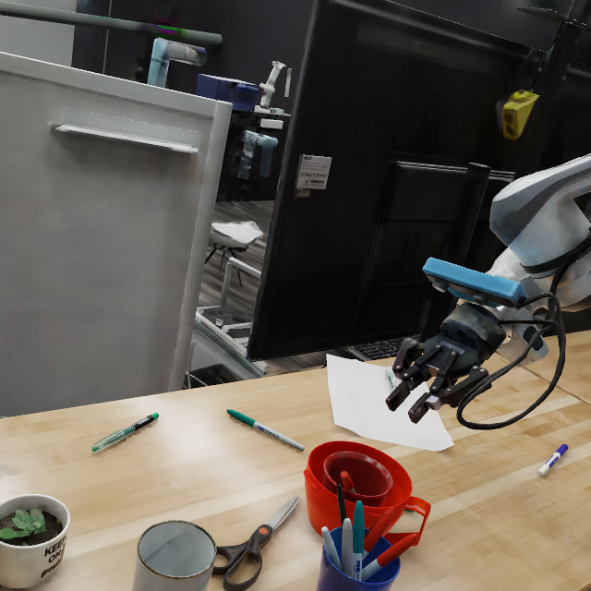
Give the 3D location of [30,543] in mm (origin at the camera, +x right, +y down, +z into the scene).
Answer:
(-268, 251, 654)

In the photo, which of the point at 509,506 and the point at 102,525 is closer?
the point at 102,525

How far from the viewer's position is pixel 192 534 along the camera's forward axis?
0.649 metres

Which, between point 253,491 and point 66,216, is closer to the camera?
point 253,491

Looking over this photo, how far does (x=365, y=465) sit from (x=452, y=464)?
26.0cm

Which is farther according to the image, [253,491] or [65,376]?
[65,376]

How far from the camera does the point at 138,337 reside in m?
2.000

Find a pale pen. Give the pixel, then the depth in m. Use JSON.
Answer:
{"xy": [259, 427], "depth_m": 1.005}

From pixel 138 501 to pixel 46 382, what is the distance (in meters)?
1.367

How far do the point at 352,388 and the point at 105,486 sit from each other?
53.4 cm

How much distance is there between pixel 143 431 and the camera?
0.941 metres

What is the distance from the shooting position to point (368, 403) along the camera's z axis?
3.858 ft

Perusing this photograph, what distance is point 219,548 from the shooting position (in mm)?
743

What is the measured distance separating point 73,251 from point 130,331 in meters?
0.298

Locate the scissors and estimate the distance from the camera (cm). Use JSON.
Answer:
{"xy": [235, 557], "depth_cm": 73.4}

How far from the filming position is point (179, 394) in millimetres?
1059

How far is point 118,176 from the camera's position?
182.2cm

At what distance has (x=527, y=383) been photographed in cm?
142.8

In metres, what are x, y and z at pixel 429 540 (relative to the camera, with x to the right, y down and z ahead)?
(0.178, 0.325, 0.855)
